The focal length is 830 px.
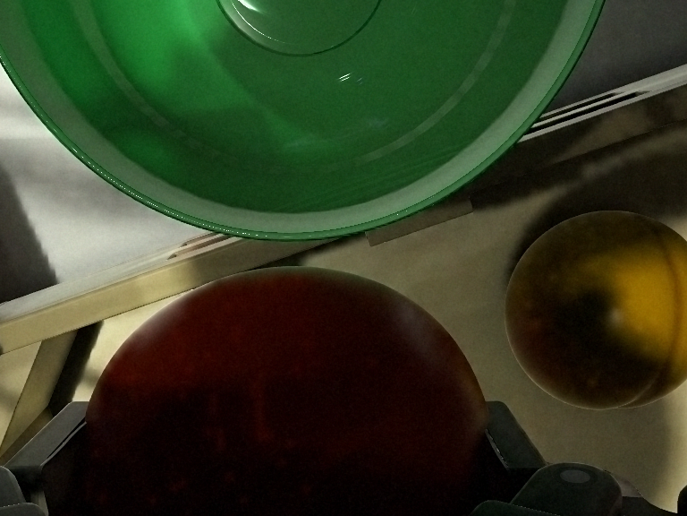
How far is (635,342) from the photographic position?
0.738ft

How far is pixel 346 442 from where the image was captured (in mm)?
117

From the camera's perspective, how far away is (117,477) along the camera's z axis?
4.94 inches

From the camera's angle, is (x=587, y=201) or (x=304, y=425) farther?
(x=587, y=201)

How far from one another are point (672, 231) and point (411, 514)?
0.156 m

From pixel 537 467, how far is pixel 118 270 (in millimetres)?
169

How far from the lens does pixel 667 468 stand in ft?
0.965

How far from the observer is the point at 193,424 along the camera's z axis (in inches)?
4.75

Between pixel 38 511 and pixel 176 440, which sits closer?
pixel 38 511

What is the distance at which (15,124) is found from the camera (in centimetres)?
27.6

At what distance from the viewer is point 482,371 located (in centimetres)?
28.7

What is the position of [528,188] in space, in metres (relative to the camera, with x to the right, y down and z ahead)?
(0.061, -0.023, 0.275)

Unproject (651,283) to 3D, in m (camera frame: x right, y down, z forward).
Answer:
(0.083, 0.007, 0.226)

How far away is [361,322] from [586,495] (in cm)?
4.3

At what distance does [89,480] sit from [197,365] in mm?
28

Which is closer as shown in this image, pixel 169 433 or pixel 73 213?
pixel 169 433

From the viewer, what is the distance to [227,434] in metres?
0.118
